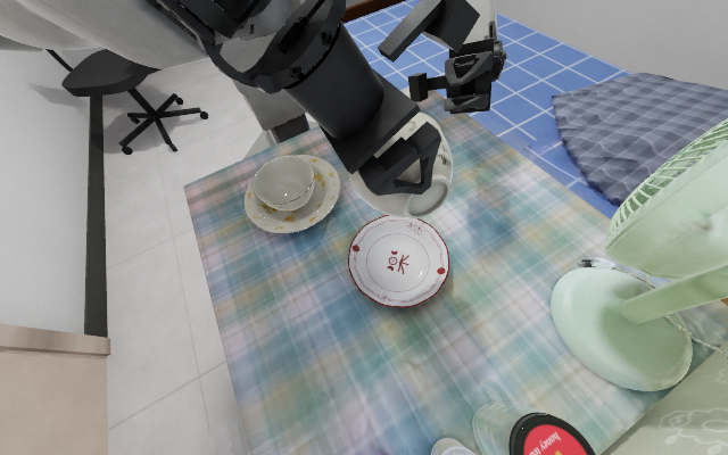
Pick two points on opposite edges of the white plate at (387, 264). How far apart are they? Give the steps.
Real size ≈ 18.2 cm
Opposite edges: (348, 261), (449, 261)
Apparent size = 449 − 348 = 101 px
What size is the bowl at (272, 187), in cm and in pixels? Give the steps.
Real size ≈ 12.5 cm
Opposite edges: (252, 183), (313, 183)
Apparent size = 313 − 252 = 61 px
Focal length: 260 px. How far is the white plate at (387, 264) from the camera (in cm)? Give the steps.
Depth = focal length × real size / apparent size = 260 × 18.2 / 101 = 46.9 cm
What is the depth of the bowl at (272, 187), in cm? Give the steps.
Depth = focal length × real size / apparent size = 260 × 12.5 / 61 = 53.3 cm
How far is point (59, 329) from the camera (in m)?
1.063
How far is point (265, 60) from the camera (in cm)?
17.0
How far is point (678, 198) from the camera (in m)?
0.222
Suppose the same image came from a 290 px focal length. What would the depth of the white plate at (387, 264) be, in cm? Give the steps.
Depth = focal length × real size / apparent size = 290 × 18.2 / 101 = 52.3 cm
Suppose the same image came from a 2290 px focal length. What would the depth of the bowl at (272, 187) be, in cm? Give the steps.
Depth = focal length × real size / apparent size = 2290 × 12.5 / 61 = 469.3 cm
